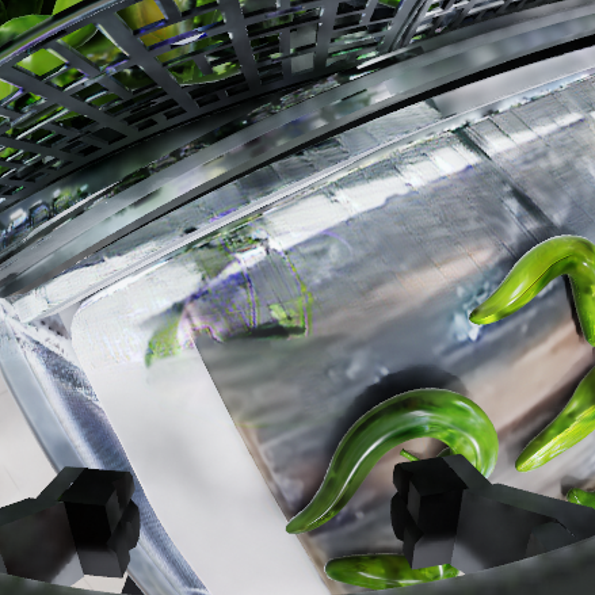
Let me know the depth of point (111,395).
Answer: Maybe 295 mm.
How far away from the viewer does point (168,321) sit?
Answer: Roughly 293 mm.
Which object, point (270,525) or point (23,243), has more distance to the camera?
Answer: point (270,525)
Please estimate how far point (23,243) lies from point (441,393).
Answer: The distance is about 305 mm.
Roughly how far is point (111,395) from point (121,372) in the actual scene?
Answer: Roughly 20 mm in a straight line.
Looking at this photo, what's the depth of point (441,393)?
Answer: Roughly 281 mm.
